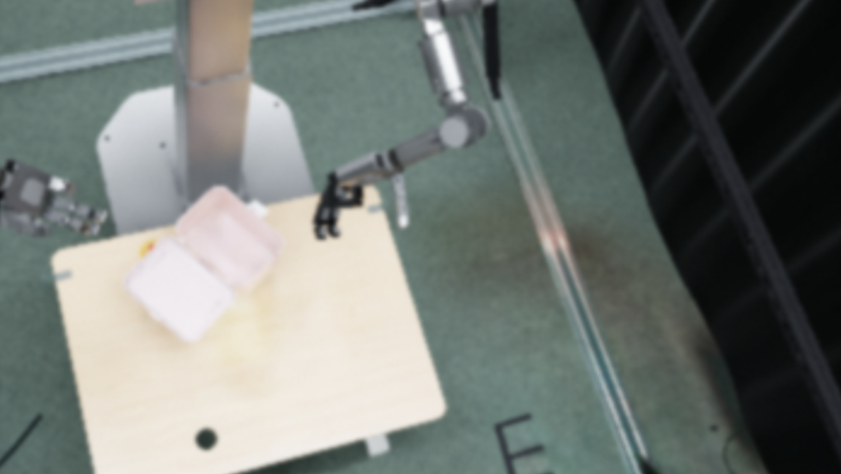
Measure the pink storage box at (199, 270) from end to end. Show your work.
True size ≈ 34.7 cm
Endpoints: (154, 316), (263, 208)
Size in pixels = sqrt((263 - 154)^2 + (316 - 208)^2) = 153 px
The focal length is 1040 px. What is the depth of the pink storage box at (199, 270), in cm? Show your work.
Depth = focal length * true size / size in pixels = 1040 * 34.7 / 153 = 235.9 cm
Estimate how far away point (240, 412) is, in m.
2.340
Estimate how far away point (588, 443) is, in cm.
302.6
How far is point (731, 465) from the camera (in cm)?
306.9
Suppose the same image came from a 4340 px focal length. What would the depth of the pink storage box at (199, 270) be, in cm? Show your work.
Depth = focal length * true size / size in pixels = 4340 * 34.7 / 153 = 984.3 cm
